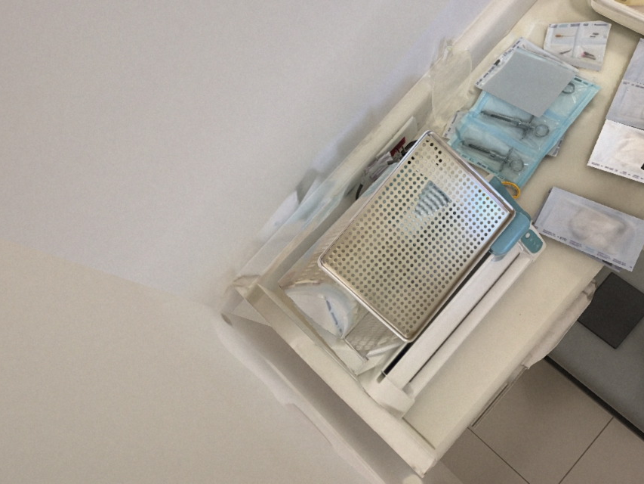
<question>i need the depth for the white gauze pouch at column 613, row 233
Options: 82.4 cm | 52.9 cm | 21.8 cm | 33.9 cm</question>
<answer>82.4 cm</answer>
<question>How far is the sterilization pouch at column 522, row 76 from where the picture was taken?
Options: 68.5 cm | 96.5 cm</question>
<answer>96.5 cm</answer>
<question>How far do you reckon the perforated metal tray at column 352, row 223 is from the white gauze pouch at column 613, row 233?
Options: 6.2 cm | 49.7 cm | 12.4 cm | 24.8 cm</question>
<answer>49.7 cm</answer>
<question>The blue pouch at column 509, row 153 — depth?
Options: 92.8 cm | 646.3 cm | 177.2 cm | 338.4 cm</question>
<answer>92.8 cm</answer>
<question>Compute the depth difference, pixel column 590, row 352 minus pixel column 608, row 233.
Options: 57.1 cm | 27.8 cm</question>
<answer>57.1 cm</answer>
